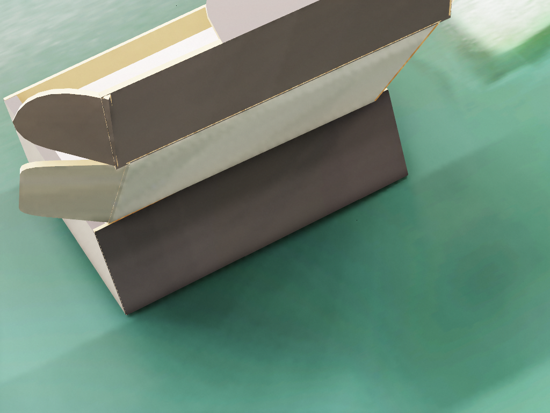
Input: How far into the scene is the point at column 194, row 11, counting from the camera (millimeters)? Digits only.
Output: 637
Input: How far into the scene is the point at column 204, row 185, counting from the camera (millimeters)? Digits only.
Output: 565
Input: How far into the scene is the point at column 393, row 144, counting from the camera (millimeters)? Digits only.
Output: 589
Input: How far into the scene is the point at column 482, row 336, counting from the camera (millimeters)? Digits only.
Output: 536
Input: How far into the scene is the point at column 475, row 154, counting from the camera (millimeters)? Digits only.
Output: 600
